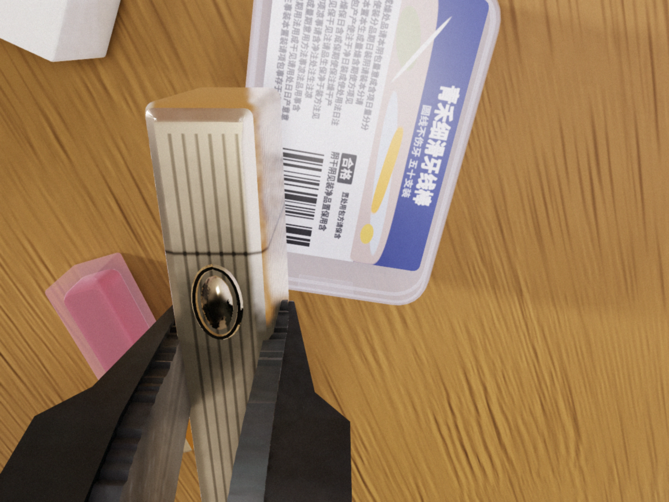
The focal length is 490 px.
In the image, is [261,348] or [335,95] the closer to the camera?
[261,348]

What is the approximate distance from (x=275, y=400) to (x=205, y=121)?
0.039 m

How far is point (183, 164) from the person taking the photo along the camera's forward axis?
0.068 m

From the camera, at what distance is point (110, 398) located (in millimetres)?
65

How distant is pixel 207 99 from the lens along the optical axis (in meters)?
0.069

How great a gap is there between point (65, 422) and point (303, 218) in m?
0.086

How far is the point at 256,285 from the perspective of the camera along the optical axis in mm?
76

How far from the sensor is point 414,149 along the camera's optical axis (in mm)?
130

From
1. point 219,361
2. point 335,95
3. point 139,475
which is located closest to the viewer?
point 139,475

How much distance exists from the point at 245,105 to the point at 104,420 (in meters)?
0.045

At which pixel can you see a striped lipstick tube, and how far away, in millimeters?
(207, 209), 71 millimeters

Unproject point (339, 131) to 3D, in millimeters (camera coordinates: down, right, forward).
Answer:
(-31, 1, 128)

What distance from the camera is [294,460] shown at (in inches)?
2.29

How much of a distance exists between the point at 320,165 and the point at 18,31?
82 mm

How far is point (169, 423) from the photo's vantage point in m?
0.073

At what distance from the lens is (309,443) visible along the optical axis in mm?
60

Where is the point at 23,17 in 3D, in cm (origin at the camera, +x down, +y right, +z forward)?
(-5.8, -7.7, 12.0)

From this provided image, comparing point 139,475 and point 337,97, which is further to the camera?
point 337,97
